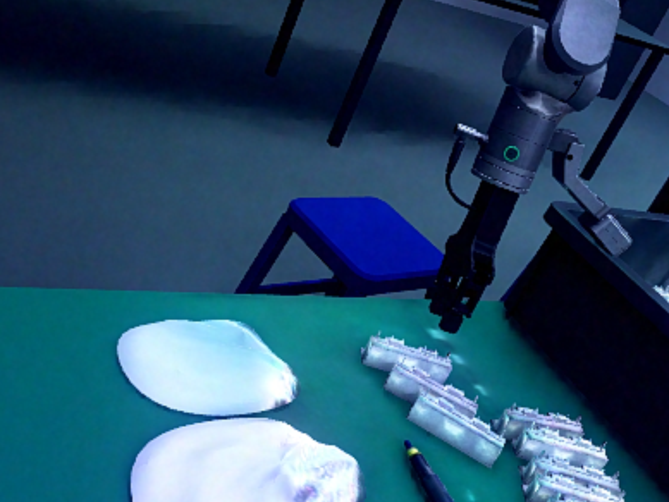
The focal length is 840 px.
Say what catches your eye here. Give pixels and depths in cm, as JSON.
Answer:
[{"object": "blue stool", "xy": [363, 260], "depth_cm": 165.8}, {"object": "white rounded mound", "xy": [183, 367], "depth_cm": 71.1}]

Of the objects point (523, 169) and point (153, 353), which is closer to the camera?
point (153, 353)

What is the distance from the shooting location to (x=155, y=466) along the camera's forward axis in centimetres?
61.2

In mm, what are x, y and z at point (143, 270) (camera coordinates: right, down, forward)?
(-490, 51, 2144)

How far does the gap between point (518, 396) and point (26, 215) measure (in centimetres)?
161.2

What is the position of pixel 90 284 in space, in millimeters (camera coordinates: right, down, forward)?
(-588, 81, 2013)

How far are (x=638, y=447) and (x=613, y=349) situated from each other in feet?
0.337

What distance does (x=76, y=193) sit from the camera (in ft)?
7.646

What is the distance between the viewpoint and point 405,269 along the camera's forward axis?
5.556 feet

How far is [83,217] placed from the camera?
2.243 meters

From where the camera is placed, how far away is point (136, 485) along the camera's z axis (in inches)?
23.57

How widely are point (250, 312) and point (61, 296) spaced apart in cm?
18.7

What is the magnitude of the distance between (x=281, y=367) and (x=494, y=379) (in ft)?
0.870

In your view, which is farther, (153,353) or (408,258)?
(408,258)

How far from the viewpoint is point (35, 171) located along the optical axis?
2.346 m

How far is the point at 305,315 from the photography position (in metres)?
0.875

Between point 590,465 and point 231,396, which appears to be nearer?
point 231,396

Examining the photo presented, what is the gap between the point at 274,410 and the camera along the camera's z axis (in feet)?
2.404
